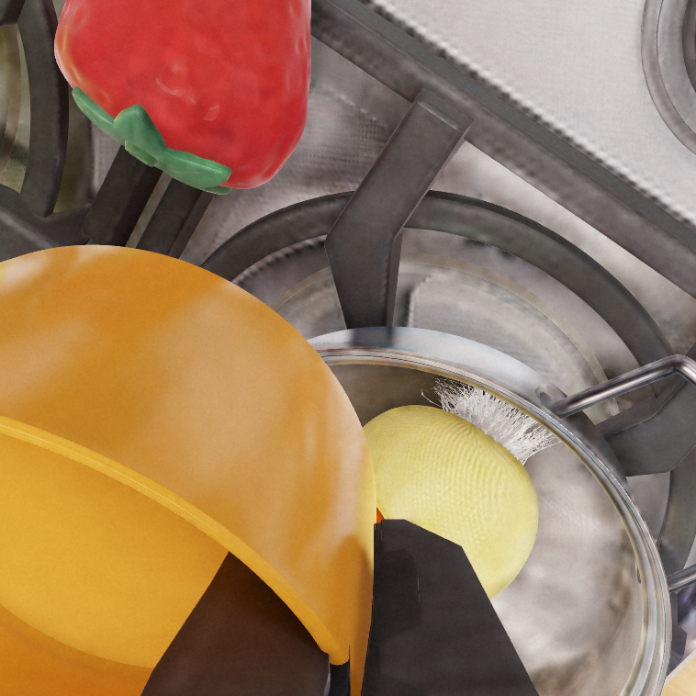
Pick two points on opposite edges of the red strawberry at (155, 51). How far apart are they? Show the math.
Physical size ≈ 3.8 cm
Endpoints: (54, 51), (311, 51)
Size in the image = 311 − 54 = 257 px
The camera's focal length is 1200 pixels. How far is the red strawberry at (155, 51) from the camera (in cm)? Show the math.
Depth = focal length × physical size / size in the image = 1200 × 3.8 / 257 = 17.7 cm
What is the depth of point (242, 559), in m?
0.092
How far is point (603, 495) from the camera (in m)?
0.218
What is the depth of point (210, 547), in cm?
15.5
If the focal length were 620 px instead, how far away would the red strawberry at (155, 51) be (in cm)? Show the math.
Depth = focal length × physical size / size in the image = 620 × 3.8 / 257 = 9.2 cm
